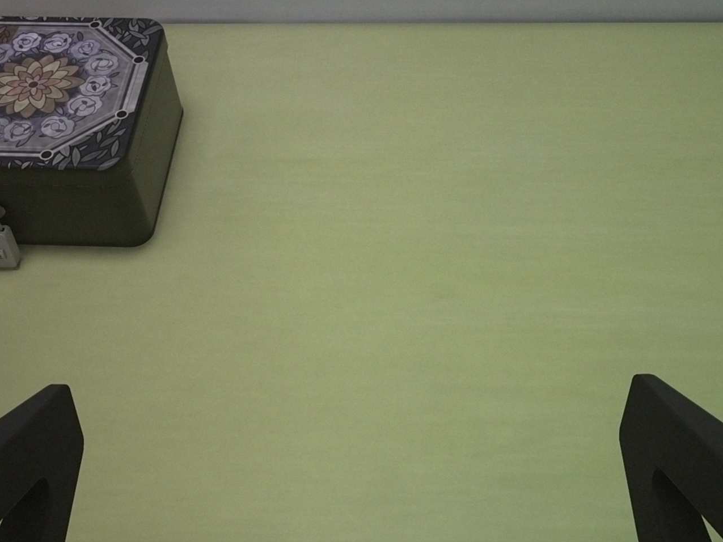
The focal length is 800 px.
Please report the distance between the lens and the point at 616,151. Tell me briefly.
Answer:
About 51.3 centimetres from the camera.
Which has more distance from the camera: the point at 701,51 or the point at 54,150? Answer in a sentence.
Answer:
The point at 701,51 is further away.
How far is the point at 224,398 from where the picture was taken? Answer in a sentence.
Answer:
I'd say 41.6 centimetres.
